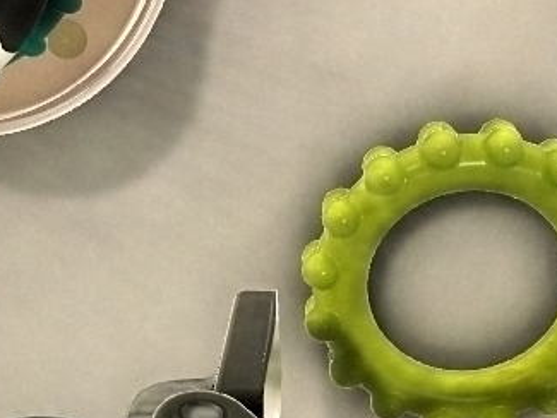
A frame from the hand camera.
is the point at (7,257) further away than 0.13 m from cam
(Y/N) -> Y
What margin of depth does the point at (153,365) have over the point at (50,19)? Reply in plain English. -> Just about 0.056 m.
Could you estimate how far the point at (319,364) is from the camera? Reply in plain English. -> That's 0.202 m.
For this image, determine the depth of the point at (290,119). Reply in plain English. -> The depth is 0.183 m.
Quick one: depth of the point at (208,86)? Reply in plain English. -> Estimated at 0.182 m.
Give me the depth of the point at (53,285). Reply in plain English. -> It's 0.198 m away.
